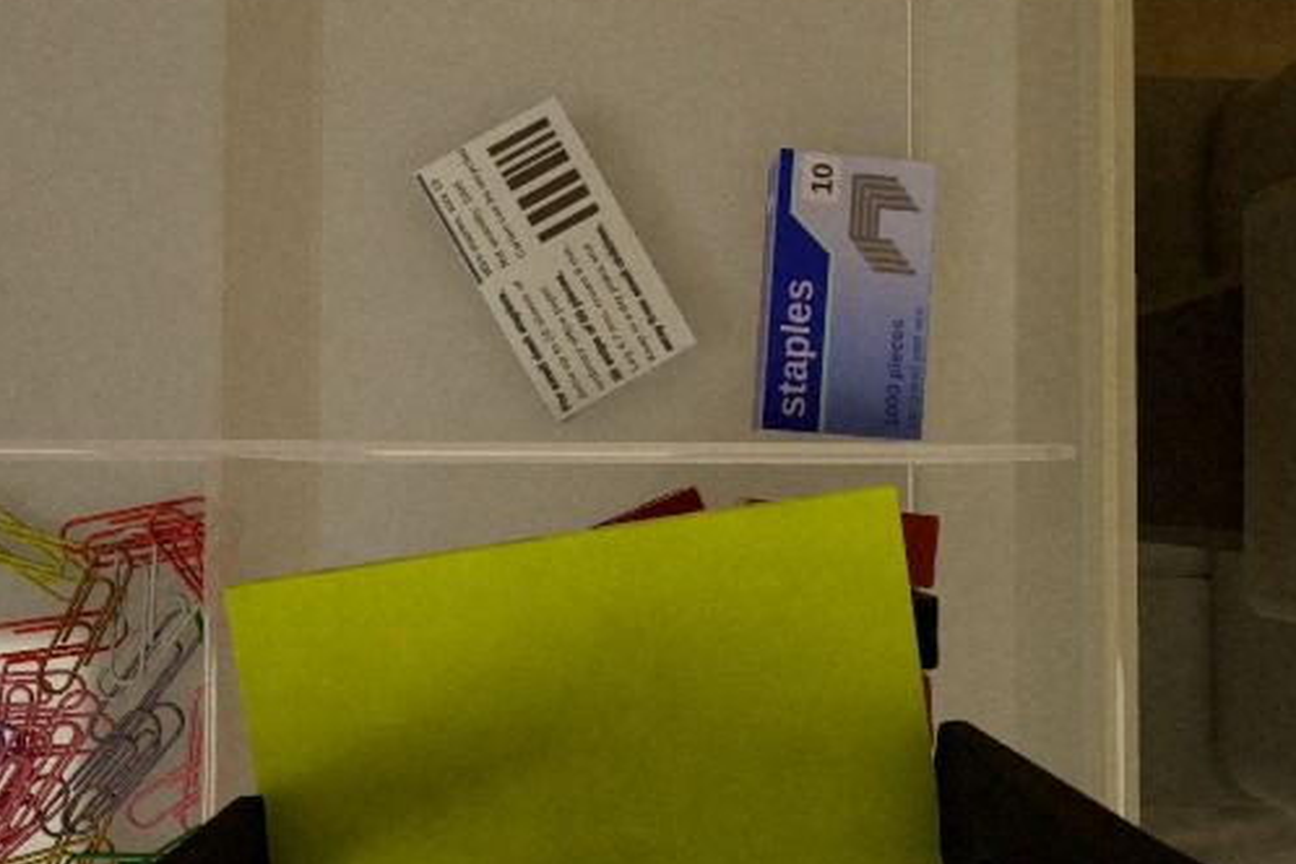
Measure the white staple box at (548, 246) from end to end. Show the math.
Real size: about 5.1 cm
Edge pixels: (484, 135), (629, 386)
Size in pixels = sqrt((629 - 484)^2 + (386 - 135)^2) = 290 px
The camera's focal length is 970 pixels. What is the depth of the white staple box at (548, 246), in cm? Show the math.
Distance = focal length * real size / size in pixels = 970 * 5.1 / 290 = 17.1 cm
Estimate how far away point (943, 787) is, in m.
0.110
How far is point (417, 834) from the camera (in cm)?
10.8
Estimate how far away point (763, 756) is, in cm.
11.0
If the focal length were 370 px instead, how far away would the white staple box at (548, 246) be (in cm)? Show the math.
Distance = focal length * real size / size in pixels = 370 * 5.1 / 290 = 6.5 cm
